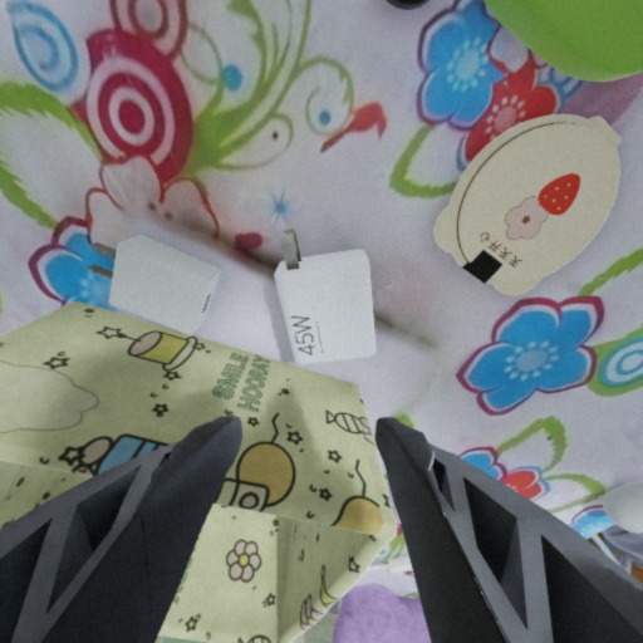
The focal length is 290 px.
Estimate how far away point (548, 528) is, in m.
0.041
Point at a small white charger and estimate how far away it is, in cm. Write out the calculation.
Position in the image: (173, 286)
Edges: (134, 315), (162, 243)
Size in the image = sqrt((162 - 134)^2 + (315 - 243)^2) = 77 px
True size: about 4.2 cm
Distance = focal length * true size / size in the image = 290 * 4.2 / 77 = 15.8 cm
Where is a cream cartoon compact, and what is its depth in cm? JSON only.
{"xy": [513, 209], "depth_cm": 13.9}
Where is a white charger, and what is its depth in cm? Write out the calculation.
Position in the image: (324, 327)
Edges: (280, 297), (371, 290)
Size in the image = sqrt((371 - 280)^2 + (297 - 290)^2) = 91 px
True size: about 4.6 cm
Distance = focal length * true size / size in the image = 290 * 4.6 / 91 = 14.7 cm
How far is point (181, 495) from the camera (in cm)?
5.4
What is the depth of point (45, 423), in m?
0.108
